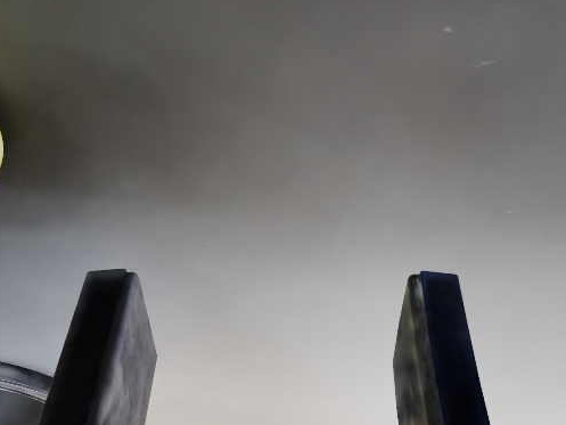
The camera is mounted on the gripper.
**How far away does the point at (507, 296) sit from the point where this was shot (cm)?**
31.9 centimeters

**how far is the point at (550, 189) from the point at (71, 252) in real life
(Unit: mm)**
212 millimeters

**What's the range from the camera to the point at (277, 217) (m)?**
0.284 meters

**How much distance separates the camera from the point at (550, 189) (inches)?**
9.7 inches

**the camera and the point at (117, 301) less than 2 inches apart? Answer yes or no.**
No

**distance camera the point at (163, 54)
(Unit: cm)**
21.3 centimeters

